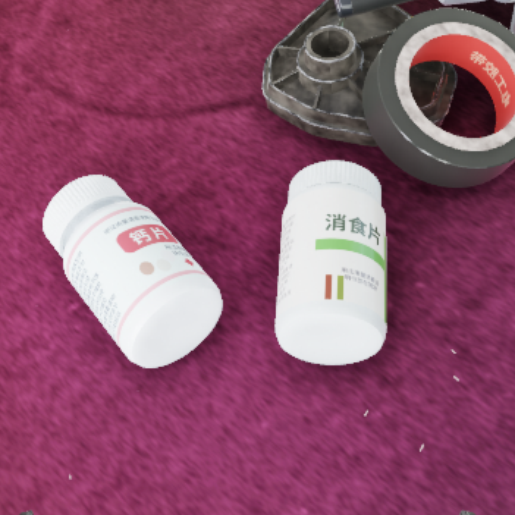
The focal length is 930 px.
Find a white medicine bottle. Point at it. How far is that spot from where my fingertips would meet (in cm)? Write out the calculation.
Where the fingertips would meet: pixel (245, 509), depth ≈ 16.5 cm
White medicine bottle: pixel (351, 225), depth ≈ 28.5 cm
Forward = object depth − fingertip depth = 28.5 − 16.5 = 12.0 cm
Right of the fingertips ≈ 3.7 cm
Down from the fingertips ≈ -6.0 cm
Distance = √(forward² + right² + down²) = √(12.0² + 3.7² + (-6.0)²) = 13.9 cm
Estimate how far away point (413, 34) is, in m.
0.32
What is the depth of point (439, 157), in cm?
30.8
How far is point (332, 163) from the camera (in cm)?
30.0
